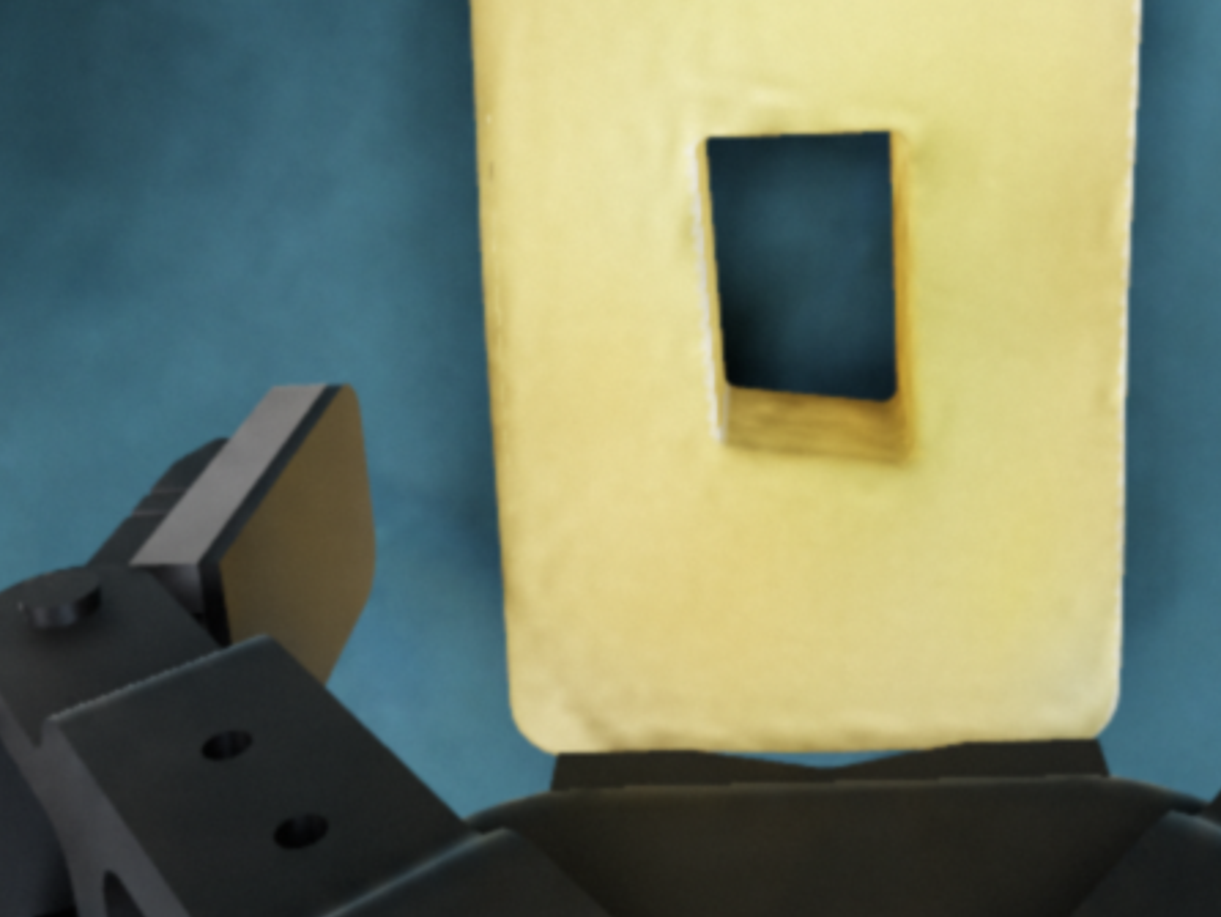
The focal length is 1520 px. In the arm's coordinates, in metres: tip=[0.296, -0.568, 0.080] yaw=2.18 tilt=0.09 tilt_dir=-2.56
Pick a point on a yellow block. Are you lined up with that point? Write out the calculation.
Yellow block: pixel (904, 15)
Going straight down, the gripper lands at: (796, 324)
Gap right in the picture ≈ 0.012 m
Gap up in the picture ≈ 0.040 m
Picture right, in the arm's axes = (cos(yaw), sin(yaw)) = (cos(2.18), sin(2.18)) = (-0.572, 0.820)
Picture up, in the arm's axes = (-sin(yaw), cos(yaw)) = (-0.820, -0.572)
Move = gap right * picture right + gap up * picture up = 0.012 * (-0.572, 0.820) + 0.040 * (-0.820, -0.572) = (-0.040, -0.013) m
New position = tip + move = (0.296, -0.568) + (-0.040, -0.013) = (0.256, -0.581) m
Length of the move = sqrt((-0.040)^2 + (-0.013)^2) = 0.042 m
Lined up (within 0.02 m)? 0.042 >= 0.02, so no
